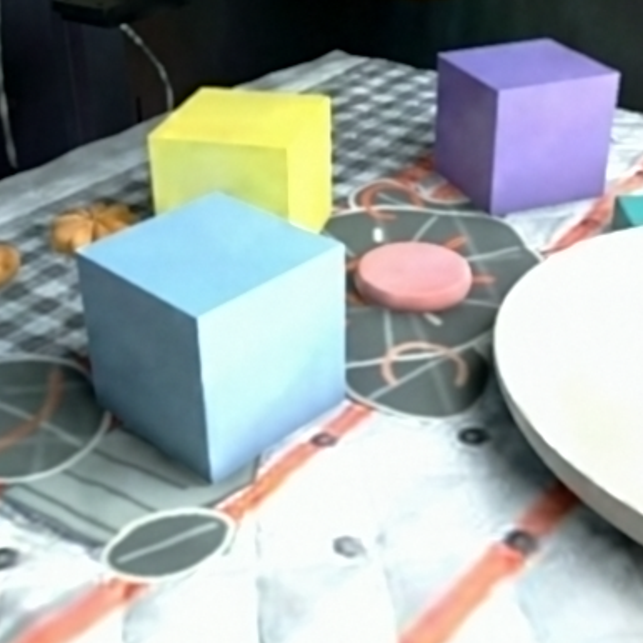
[request] Report the depth value at the pink cookie at (390, 280). Measure in centimetres.
[reply] ~38.8 cm.
[request] Work out how far pixel (528, 235) is from the camera's viewpoint. Measure in centimetres.
[reply] ~44.0 cm.
[request] How far from the light blue cube at (229, 353) is the pink cookie at (390, 280) in centimetres?
[reply] ~11.9 cm.
